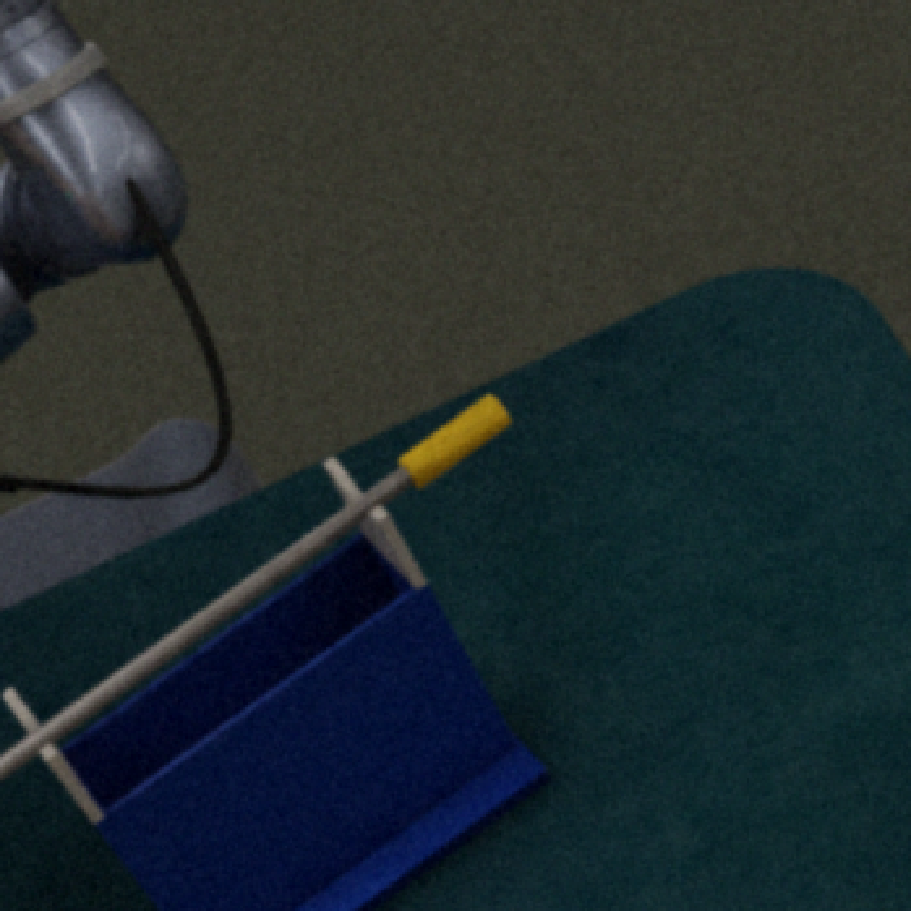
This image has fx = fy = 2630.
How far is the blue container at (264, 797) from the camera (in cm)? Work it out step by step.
Physical size ≈ 15.6 cm
Edges: (136, 881), (462, 647)
Size in pixels = √((462 - 136)² + (881 - 647)²) = 401 px
Distance = focal length · physical size / size in pixels = 2630 · 15.6 / 401 = 102.3 cm
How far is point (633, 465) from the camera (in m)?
1.166
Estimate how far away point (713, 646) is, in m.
1.077
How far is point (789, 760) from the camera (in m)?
1.022
